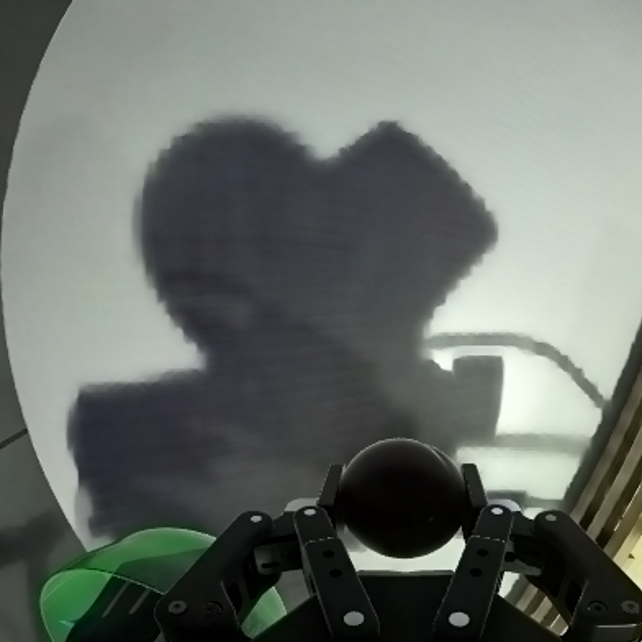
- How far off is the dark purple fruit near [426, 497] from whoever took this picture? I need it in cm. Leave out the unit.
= 14.3
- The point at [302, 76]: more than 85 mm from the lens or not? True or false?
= true
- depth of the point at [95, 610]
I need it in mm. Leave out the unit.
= 176
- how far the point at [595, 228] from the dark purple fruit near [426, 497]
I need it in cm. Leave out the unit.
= 14.9
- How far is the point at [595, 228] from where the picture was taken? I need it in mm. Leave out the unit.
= 176
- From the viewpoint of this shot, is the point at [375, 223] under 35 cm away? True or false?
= true
